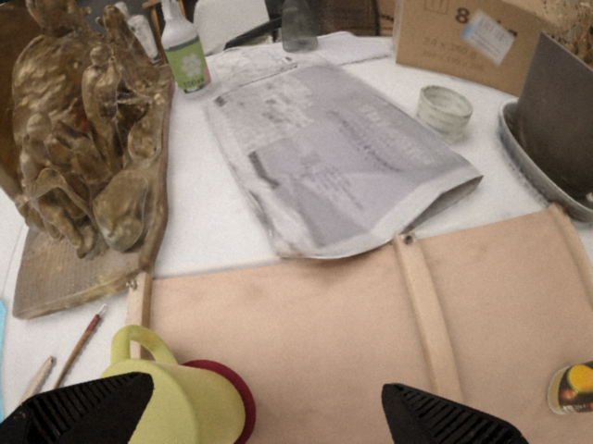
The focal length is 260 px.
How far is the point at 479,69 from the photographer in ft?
1.372

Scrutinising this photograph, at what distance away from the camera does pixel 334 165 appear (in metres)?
0.311

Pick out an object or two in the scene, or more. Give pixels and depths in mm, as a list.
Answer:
- grey printed papers (335, 138): 331 mm
- translucent grey bottle (293, 26): 468 mm
- white green spray bottle (187, 67): 385 mm
- white paper sheet (351, 50): 519 mm
- crumpled whitish sheet (267, 63): 473 mm

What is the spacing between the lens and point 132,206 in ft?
0.774

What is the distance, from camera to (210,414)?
0.118 m

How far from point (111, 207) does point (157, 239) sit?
0.066m

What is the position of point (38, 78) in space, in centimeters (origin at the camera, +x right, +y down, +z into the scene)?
(-33.0, -18.4, 18.4)

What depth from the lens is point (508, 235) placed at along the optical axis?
24.5 centimetres

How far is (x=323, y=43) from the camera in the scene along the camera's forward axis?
55.3cm

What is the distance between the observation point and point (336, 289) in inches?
9.21

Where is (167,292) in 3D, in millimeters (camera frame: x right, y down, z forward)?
(-132, 72, 242)

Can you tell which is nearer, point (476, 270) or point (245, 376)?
point (245, 376)

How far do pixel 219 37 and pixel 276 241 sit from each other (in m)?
1.418

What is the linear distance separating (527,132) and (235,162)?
1.413 feet

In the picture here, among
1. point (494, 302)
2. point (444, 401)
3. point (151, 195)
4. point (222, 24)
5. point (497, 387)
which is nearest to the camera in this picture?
point (444, 401)

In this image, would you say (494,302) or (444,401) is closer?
(444,401)

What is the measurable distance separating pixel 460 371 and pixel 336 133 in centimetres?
31.0

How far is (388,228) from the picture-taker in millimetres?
258
